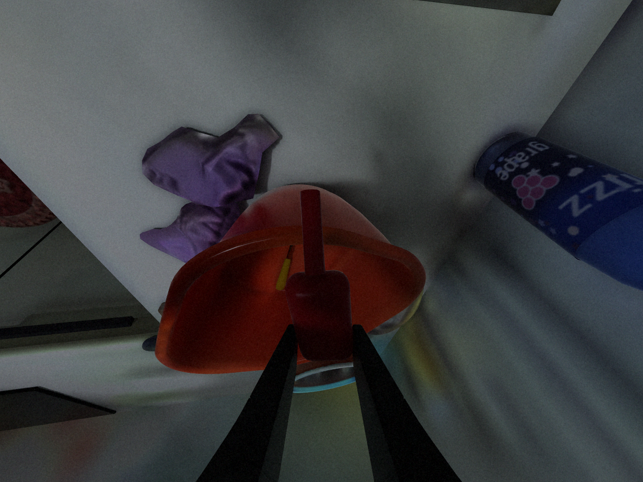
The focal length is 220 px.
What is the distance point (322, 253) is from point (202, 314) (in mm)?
252

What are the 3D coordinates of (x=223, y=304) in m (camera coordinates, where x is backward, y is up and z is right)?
(-0.311, -0.091, -0.141)

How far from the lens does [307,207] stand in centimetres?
8.1

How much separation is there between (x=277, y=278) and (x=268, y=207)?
20.0 centimetres

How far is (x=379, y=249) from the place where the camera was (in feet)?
0.490

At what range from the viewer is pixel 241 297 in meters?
0.342

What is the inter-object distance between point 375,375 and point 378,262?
195mm

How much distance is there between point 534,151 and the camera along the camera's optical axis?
210mm

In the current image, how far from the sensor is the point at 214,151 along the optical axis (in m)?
0.201

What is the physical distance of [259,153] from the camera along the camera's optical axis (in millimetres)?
202

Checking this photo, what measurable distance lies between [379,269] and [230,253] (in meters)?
0.194

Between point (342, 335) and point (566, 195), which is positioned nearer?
point (342, 335)

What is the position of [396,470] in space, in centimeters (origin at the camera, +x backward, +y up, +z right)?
(-5.9, -6.2, 2.0)

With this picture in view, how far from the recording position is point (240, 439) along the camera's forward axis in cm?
6.4

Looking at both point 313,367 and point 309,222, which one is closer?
point 309,222

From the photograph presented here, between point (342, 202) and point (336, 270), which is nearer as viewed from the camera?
point (336, 270)

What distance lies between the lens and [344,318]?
0.088 meters
